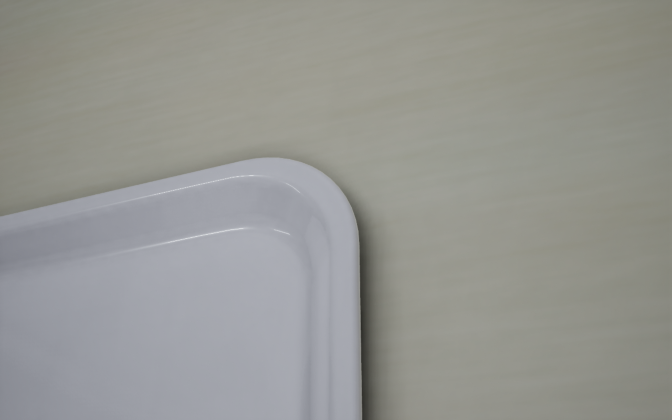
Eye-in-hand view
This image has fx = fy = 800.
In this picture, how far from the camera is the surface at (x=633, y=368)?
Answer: roughly 6 inches
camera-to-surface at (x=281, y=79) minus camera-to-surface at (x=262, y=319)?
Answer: roughly 2 inches
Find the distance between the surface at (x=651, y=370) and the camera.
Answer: roughly 6 inches
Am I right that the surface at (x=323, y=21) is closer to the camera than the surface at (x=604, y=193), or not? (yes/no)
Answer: no
